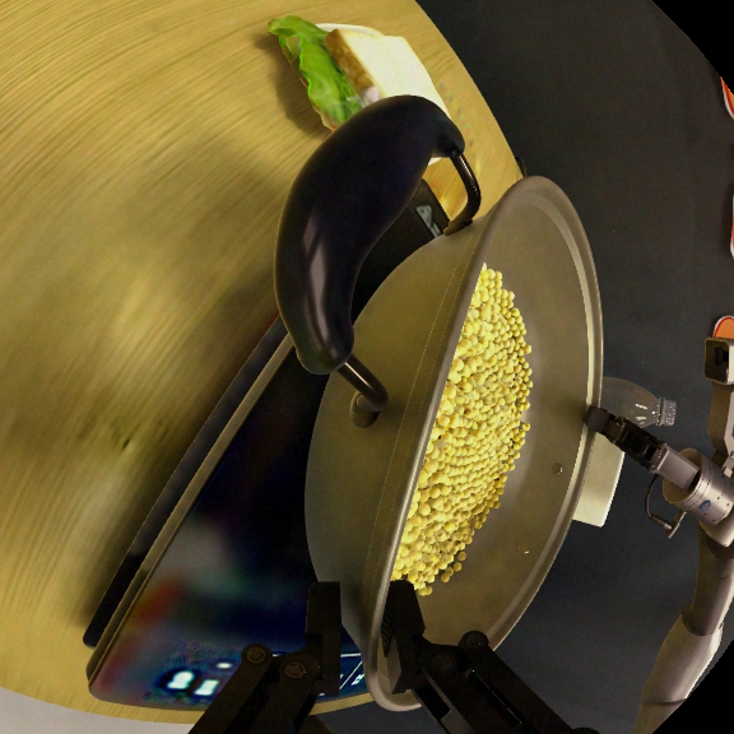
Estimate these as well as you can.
fingertip line-up move for point <523, 241>:
10.8 centimeters right, 11.2 centimeters up
forward reach from the jaw tips to point <595, 296>:
12.8 centimeters
point <595, 296> lateral position vs fingertips:
18.7 centimeters right
point <221, 528> L-R distance from jaws:
5.2 centimeters left
point <221, 528> depth along approach from the fingertips:
3.5 centimeters
fingertips to point <523, 241> along approach axis:
11.7 centimeters
